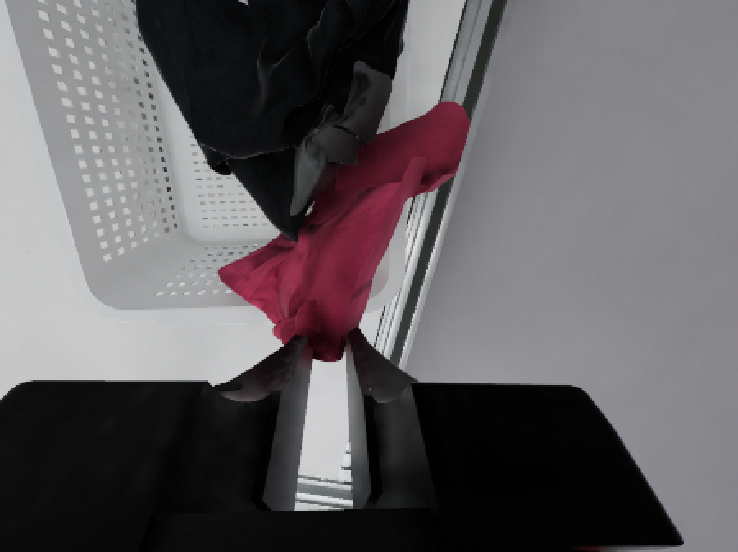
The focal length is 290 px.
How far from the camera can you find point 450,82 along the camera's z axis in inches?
11.63

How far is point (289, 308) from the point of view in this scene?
149 millimetres

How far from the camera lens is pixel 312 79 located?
154 mm

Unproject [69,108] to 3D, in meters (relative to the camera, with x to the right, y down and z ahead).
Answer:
(-0.220, -0.123, 0.185)

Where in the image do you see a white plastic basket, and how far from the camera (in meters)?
(110, 289), 0.220 meters

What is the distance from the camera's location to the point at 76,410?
2.7 centimetres

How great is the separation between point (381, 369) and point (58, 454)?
7.1cm

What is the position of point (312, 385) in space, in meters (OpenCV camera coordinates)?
(-0.079, 0.143, 0.380)

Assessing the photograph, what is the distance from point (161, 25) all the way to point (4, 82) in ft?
0.74

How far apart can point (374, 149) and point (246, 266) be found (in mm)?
142

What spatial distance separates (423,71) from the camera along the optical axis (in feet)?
0.92

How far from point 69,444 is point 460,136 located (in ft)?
0.47

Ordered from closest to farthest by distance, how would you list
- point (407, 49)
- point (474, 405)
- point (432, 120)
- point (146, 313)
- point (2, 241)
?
point (474, 405) → point (432, 120) → point (407, 49) → point (146, 313) → point (2, 241)

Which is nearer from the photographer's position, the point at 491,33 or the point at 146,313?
the point at 146,313

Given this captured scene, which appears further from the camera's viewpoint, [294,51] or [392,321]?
[392,321]

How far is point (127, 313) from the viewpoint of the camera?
0.21 m

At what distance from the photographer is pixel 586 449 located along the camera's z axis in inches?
1.17

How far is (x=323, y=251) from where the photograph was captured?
0.14m
